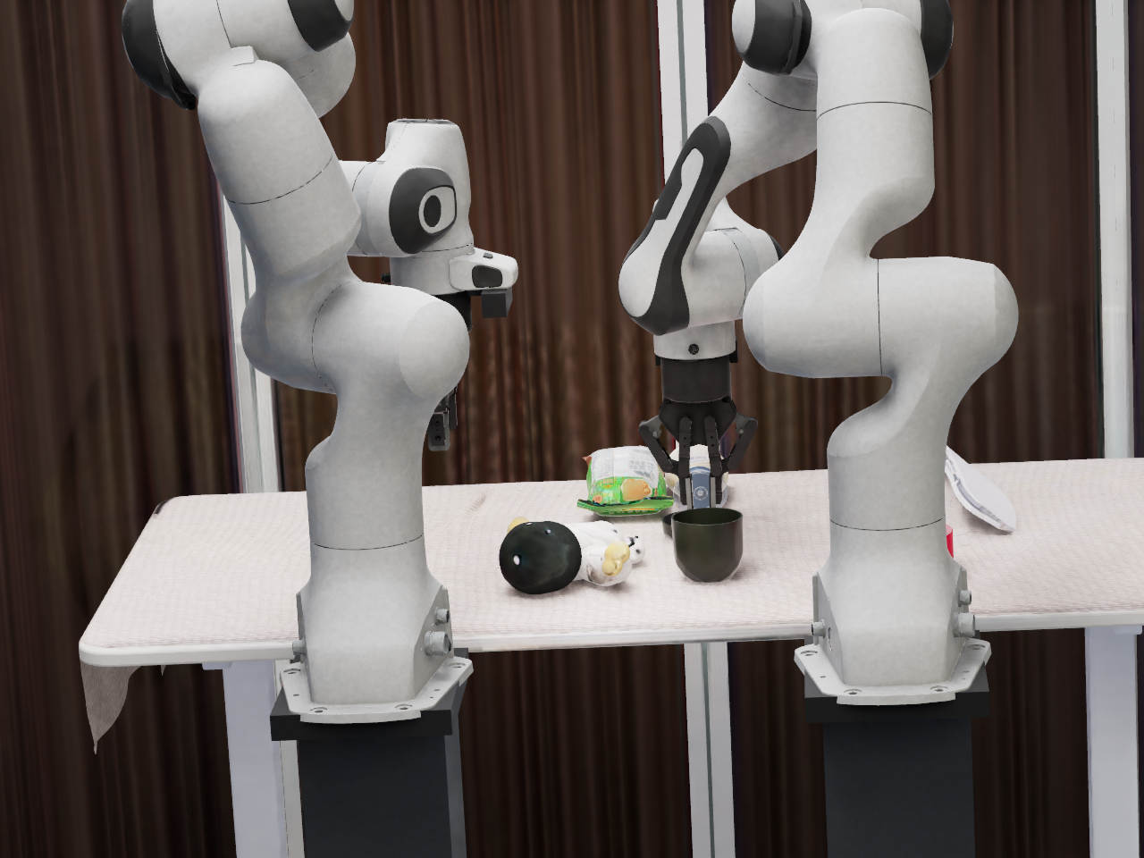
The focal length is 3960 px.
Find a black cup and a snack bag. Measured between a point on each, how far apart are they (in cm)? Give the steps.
Black cup: at (721, 544), depth ≈ 412.8 cm
Snack bag: at (627, 491), depth ≈ 442.2 cm
Difference in the image plane ≈ 10.7 cm
Depth difference = 442.2 - 412.8 = 29.4 cm
Straight-line distance = sqrt(difference in the image plane^2 + depth difference^2) = sqrt(10.7^2 + 29.4^2) = 31.3 cm
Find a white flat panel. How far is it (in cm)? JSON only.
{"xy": [969, 489], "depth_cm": 432.3}
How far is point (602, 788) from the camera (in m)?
4.960
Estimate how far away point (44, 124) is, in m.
4.701
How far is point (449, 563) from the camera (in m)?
4.284
